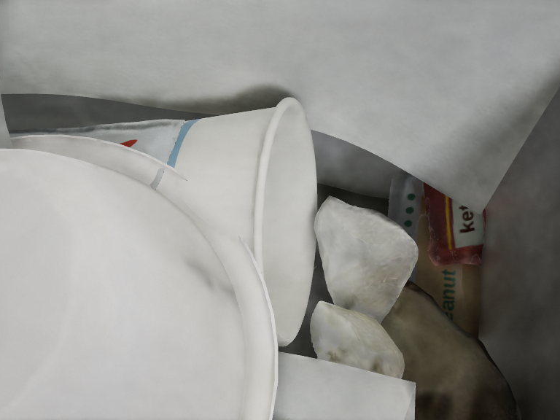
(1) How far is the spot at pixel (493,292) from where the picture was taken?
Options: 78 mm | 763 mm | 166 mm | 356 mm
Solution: 356 mm
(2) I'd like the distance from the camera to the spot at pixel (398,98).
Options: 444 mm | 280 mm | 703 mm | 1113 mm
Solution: 280 mm
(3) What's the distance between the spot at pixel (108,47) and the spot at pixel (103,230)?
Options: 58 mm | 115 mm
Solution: 115 mm
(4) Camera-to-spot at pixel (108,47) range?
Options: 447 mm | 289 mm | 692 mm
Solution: 289 mm
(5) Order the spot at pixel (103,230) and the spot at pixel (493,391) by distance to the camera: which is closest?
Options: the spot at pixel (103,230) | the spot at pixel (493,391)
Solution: the spot at pixel (103,230)
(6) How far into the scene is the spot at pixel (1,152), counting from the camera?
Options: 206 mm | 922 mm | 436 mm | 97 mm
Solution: 206 mm
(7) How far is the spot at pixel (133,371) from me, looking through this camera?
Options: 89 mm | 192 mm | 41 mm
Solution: 192 mm
